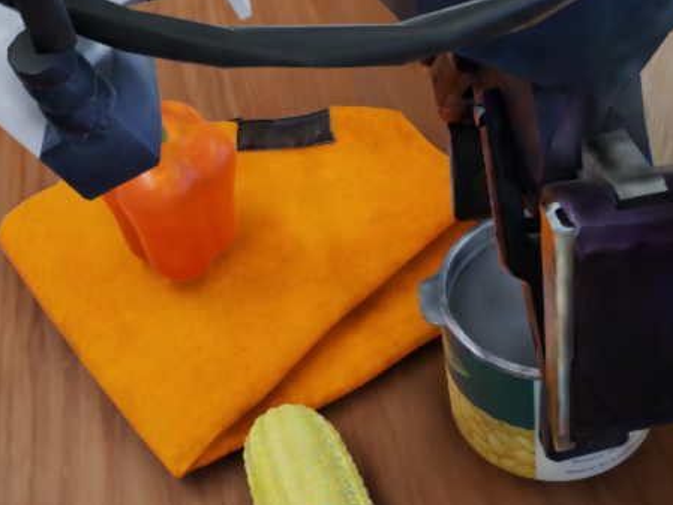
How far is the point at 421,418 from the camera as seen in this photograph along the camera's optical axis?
335mm

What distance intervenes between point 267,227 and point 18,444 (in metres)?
0.119

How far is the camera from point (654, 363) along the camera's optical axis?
0.201 m

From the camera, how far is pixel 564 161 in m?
0.204

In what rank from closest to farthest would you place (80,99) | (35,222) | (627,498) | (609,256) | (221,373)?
(80,99)
(609,256)
(627,498)
(221,373)
(35,222)

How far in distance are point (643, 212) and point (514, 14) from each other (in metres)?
0.069

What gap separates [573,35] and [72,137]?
0.345 feet

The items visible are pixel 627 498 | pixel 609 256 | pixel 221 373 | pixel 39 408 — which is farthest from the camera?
pixel 39 408

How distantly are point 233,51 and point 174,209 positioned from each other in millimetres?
224

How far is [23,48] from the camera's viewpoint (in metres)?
0.112

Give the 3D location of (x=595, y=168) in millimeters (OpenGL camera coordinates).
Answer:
(49, 16, -195)

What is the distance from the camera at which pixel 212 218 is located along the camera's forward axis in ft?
1.165

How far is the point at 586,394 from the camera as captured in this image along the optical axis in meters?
0.204

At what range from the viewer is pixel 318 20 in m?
0.506

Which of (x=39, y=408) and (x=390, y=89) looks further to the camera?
(x=390, y=89)

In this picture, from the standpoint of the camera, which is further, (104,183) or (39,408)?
(39,408)

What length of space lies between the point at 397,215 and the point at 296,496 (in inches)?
4.97

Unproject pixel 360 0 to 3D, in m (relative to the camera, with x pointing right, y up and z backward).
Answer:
(0.012, 0.126, -0.512)

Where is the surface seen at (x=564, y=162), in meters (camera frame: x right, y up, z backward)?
(0.045, 0.018, -0.204)

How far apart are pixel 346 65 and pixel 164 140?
0.763 feet

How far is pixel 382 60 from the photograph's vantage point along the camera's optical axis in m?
0.118

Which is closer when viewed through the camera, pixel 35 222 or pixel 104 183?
pixel 104 183

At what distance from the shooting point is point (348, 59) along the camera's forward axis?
0.116 metres
